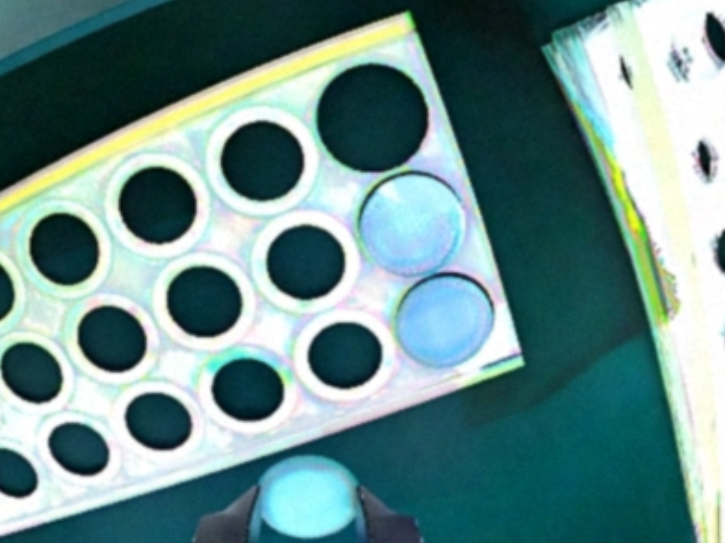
[request] to point at the white holed sheet at <158, 138> how must the gripper move in left right and up down
(Unit: cm)
[reply] 4.5 cm to the left and 10.7 cm up, roughly.
[request] to point at the white perforated sheet at <672, 113> how must the gripper move in left right and up down
(Unit: cm)
[reply] 11.3 cm to the right and 12.0 cm up, roughly.
